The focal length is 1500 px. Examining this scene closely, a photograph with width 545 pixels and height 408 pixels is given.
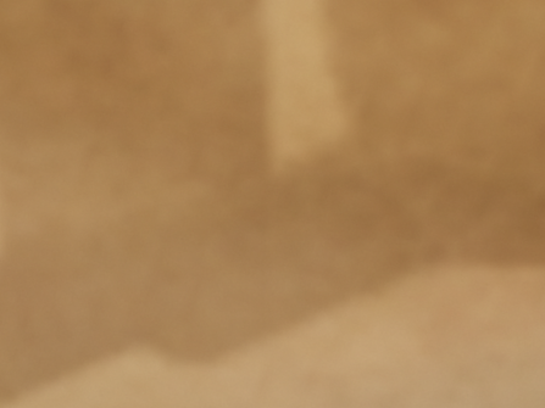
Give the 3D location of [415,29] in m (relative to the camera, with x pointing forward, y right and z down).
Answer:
(0.099, 0.010, -0.012)

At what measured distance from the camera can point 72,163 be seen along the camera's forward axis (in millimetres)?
104

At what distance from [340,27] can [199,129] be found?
12 millimetres

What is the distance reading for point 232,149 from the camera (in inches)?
4.04

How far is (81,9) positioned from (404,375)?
3.4 centimetres

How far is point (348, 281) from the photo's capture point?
0.10 metres

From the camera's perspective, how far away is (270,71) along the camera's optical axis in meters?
0.10

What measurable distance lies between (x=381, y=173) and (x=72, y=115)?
0.02 meters

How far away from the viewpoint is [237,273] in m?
0.11

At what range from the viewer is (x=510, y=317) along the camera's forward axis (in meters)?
0.10

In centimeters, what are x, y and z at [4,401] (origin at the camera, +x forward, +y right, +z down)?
(11.0, -1.9, 1.4)

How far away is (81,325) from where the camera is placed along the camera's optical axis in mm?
108

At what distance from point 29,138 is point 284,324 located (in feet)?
0.07

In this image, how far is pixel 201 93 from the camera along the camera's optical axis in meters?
0.10

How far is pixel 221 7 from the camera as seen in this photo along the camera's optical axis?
100 mm

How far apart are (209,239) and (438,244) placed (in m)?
0.02

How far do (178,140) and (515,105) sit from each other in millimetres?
23

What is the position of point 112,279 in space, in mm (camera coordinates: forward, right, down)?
(106, -11, 5)
